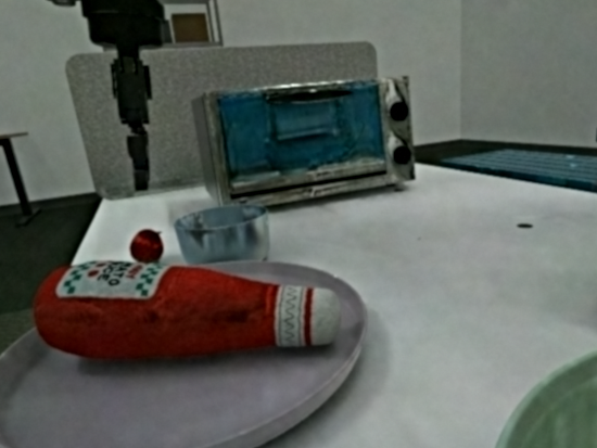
Can I get the width of the red ketchup bottle? 6.3 centimetres
When you look at this photo, can you tell me which of the two, the red ketchup bottle or the red round fruit, is positioned farther away from the camera that took it? The red round fruit
How long is the red ketchup bottle physically? 21.2 centimetres
What's the distance between the red ketchup bottle near 131,310 and the red round fruit near 149,241? 25.4 centimetres
